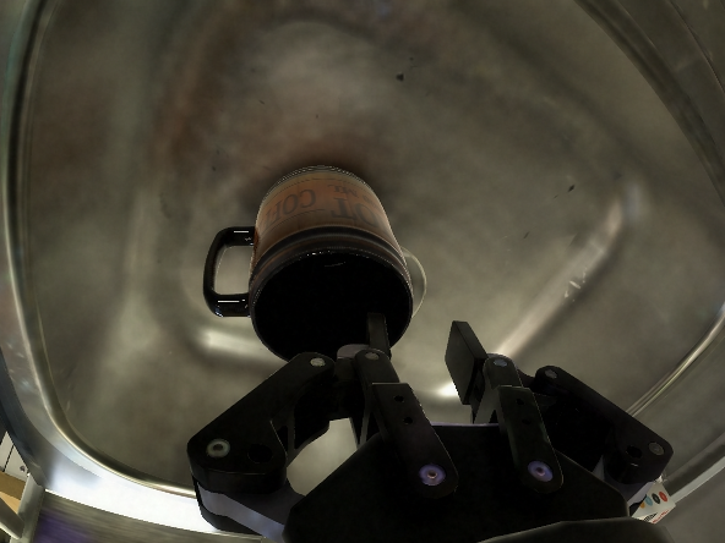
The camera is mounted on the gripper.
1. How far are the tips of the gripper jaws from the coffee mug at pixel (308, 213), in m?
The gap is 0.082 m.
2. Give me the side offset to the spot at pixel (490, 314), measured from the fingertips. Measure in m.
Probably 0.110 m right.
3. The spot at pixel (176, 72) is the target. How far do I shift sideways and vertically to align, in m?
0.131 m left and 0.135 m up.
4. For alignment with the spot at pixel (682, 250), how should the TCP move across and up or down in its own frame, in m?
0.234 m right and 0.038 m up should do it.
5. Quick check: fingertips to the spot at pixel (490, 314), along the approach axis, how far, in m?
It's 0.179 m.
6. Would the gripper still be short of the spot at pixel (176, 72) after advancing 0.03 m in the direction it points? Write 1 for yes and 0 for no.
1
